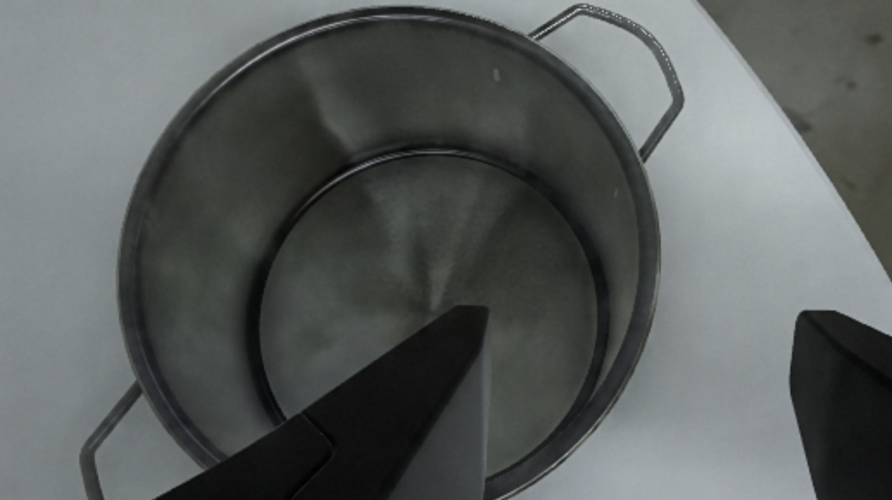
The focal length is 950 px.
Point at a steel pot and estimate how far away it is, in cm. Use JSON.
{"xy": [292, 238], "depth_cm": 23.7}
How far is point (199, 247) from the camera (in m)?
0.195
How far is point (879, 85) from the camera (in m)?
1.087
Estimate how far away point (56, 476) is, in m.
0.218
